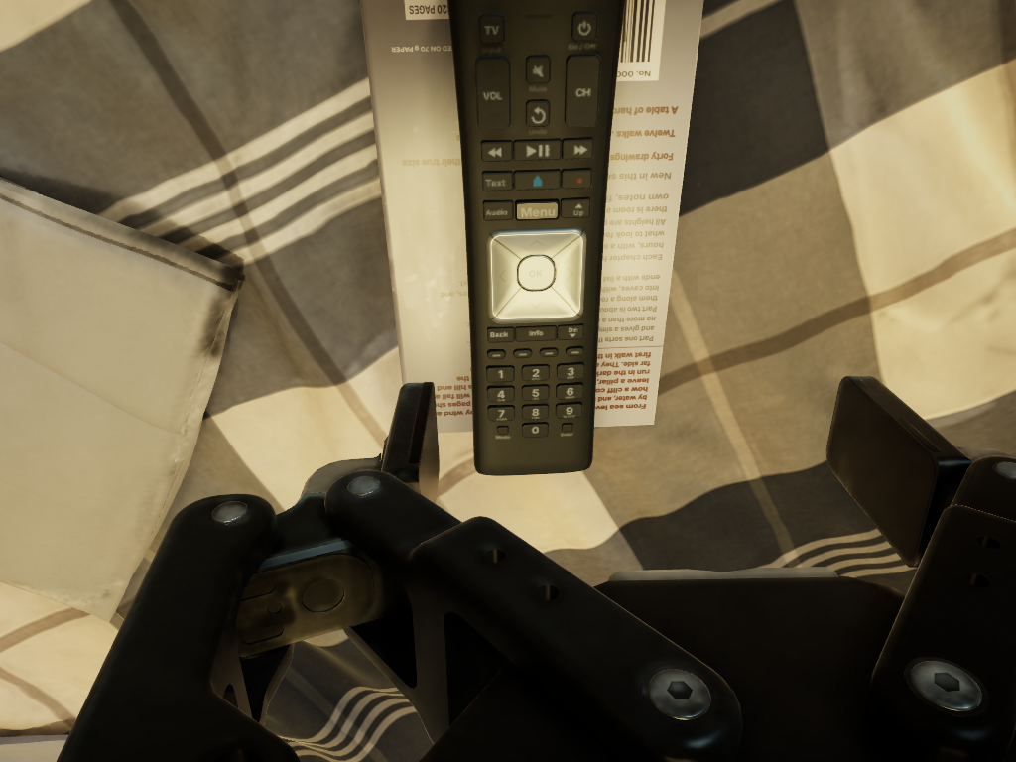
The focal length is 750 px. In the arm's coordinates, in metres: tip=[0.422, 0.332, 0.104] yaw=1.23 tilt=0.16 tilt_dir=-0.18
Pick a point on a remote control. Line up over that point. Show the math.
Remote control: at (532, 61)
Where the gripper would land: (573, 232)
Gap right in the image ~ -0.015 m
Gap up in the image ~ 0.053 m
Image right, in the arm's axes = (cos(yaw), sin(yaw)) = (cos(1.23), sin(1.23)) = (0.334, 0.942)
Image up, in the arm's axes = (-sin(yaw), cos(yaw)) = (-0.942, 0.334)
Move = gap right * image right + gap up * image up = -0.015 * (0.334, 0.942) + 0.053 * (-0.942, 0.334) = (-0.055, 0.004) m
Target = tip + move = (0.422, 0.332) + (-0.055, 0.004) = (0.367, 0.336) m
Distance to move = sqrt((-0.055)**2 + 0.004**2) = 0.055 m
Already lined up (within 0.02 m)? 0.055 >= 0.02, so no
